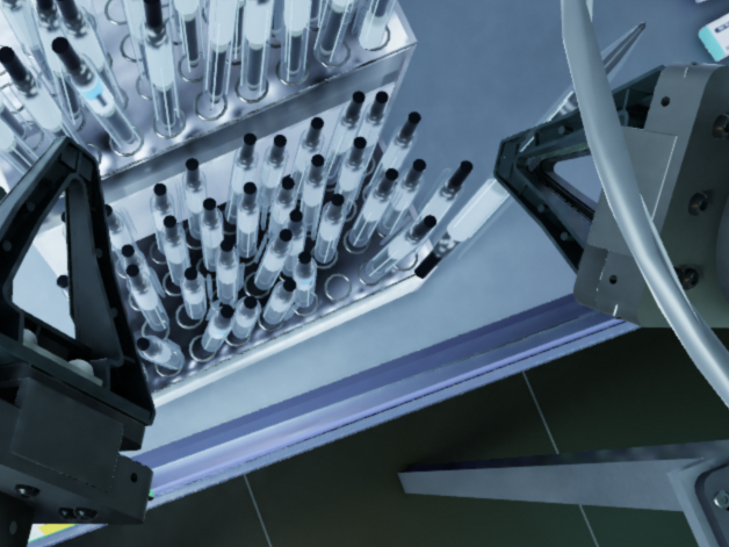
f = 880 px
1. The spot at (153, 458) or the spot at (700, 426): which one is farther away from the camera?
spot at (700, 426)
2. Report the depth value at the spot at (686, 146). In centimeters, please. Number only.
22.4
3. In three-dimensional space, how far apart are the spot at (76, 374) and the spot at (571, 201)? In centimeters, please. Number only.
18.5
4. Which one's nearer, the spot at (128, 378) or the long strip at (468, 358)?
spot at (128, 378)
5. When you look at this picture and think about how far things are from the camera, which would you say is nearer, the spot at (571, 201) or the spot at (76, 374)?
spot at (76, 374)
